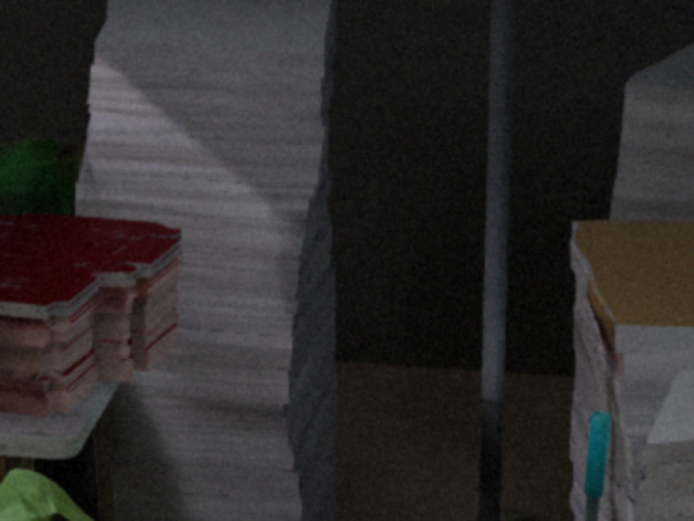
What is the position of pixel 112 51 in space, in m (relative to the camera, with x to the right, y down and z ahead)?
(-0.347, -0.308, 4.414)

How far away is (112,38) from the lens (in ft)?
14.512

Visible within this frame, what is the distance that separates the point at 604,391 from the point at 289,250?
863 millimetres

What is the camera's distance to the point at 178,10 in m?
4.591

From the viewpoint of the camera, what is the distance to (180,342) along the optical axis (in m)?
4.551

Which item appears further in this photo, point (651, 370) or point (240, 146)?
point (240, 146)

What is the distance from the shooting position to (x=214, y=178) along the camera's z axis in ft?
14.716

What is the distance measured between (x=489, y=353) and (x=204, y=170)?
51.8 centimetres

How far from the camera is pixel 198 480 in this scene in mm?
4623

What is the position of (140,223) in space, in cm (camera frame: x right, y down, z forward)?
(-26.7, -4.8, 385.2)

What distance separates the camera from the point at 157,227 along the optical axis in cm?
383.5

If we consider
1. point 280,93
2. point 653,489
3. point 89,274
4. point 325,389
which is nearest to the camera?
point 653,489

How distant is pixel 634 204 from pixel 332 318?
0.535 m

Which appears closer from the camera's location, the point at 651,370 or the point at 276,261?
the point at 651,370

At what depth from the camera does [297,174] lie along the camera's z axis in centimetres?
447.2

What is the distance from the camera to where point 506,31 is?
14.493 ft

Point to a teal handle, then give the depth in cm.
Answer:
(598, 442), 358.2 cm

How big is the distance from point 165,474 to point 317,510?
1.293 ft
